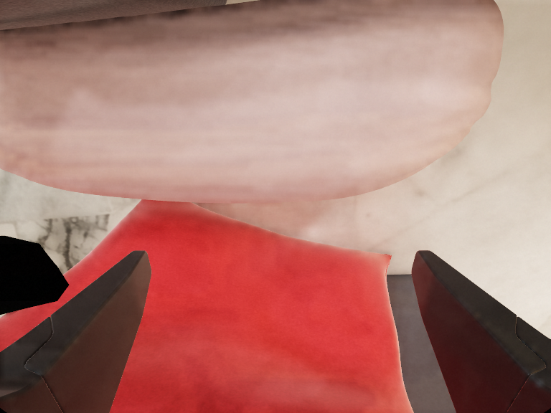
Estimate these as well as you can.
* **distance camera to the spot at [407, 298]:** 57.3cm
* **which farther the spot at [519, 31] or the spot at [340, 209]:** the spot at [340, 209]
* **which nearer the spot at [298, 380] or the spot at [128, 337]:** the spot at [128, 337]
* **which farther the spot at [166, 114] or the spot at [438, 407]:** the spot at [438, 407]
